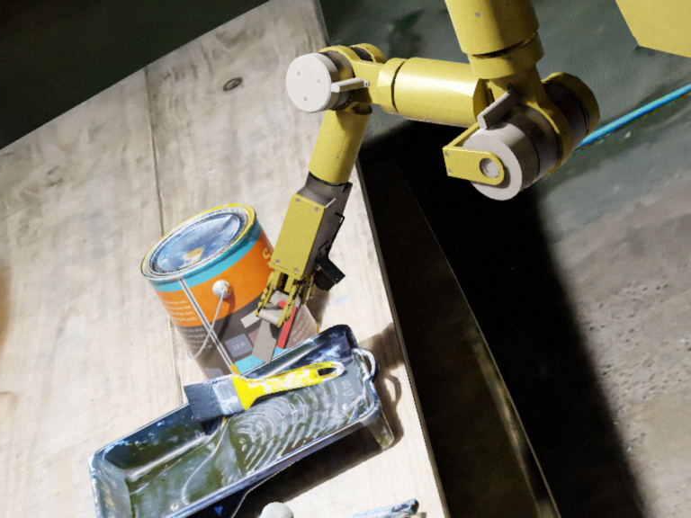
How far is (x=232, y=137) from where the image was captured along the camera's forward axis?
14.837ft

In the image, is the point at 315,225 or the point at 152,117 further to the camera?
the point at 152,117

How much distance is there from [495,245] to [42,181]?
99.1 cm

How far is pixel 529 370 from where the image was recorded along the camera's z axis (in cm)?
503.5

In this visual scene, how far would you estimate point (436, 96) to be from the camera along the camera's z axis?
3.37m

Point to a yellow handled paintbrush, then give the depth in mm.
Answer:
[208, 403], 3721 mm

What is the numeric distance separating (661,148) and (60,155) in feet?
3.80

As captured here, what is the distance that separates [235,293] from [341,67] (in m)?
0.42

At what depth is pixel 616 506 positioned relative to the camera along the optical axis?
4587 mm

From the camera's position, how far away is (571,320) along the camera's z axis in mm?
5099

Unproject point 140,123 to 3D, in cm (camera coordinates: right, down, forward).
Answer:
(-30.0, -19.8, 474.0)

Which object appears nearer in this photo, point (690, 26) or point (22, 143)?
point (690, 26)

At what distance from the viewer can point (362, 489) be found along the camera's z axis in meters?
3.48

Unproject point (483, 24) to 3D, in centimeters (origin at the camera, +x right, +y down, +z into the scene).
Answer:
(13.6, -23.1, 318.9)

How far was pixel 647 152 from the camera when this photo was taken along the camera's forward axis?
5.47m

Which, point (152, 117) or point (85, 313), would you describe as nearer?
point (85, 313)

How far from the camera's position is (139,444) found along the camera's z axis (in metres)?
3.75

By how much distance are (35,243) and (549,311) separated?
98.5cm
